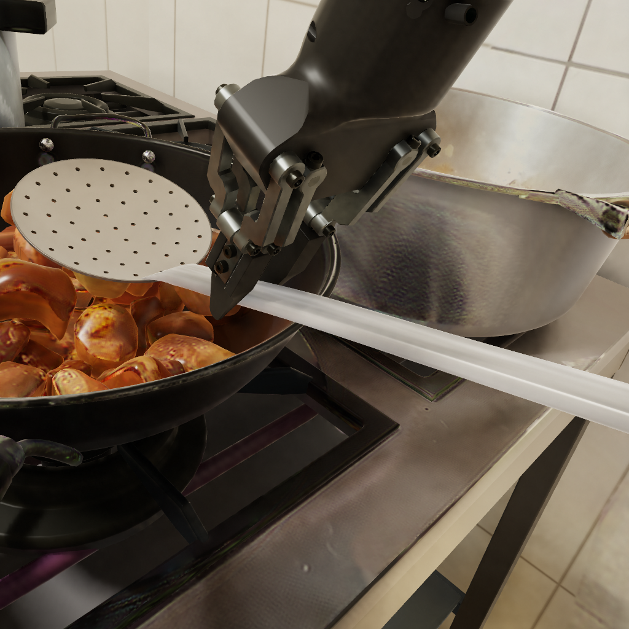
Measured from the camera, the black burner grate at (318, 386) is 41 centimetres away.
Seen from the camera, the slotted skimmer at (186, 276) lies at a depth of 29 centimetres.
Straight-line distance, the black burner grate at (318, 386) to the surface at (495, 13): 29 centimetres.
